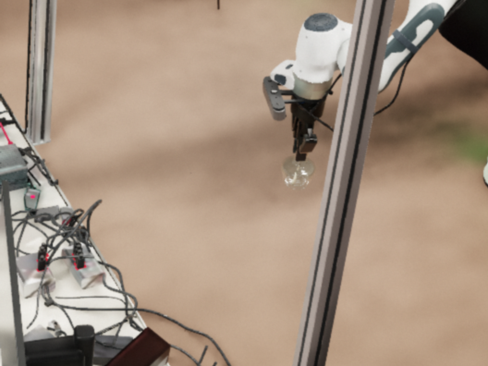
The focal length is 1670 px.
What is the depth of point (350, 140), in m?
2.507
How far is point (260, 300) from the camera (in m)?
3.490
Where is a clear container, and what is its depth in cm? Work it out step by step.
Pixel: (301, 179)
Opposite edges: (282, 174), (316, 169)
Apparent size = √((316 - 282)² + (174 - 169)²) = 34 px
Physical size ≈ 7.6 cm
Depth = focal length · physical size / apparent size = 1670 · 7.6 / 34 = 373.3 cm
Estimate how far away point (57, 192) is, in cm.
369.6
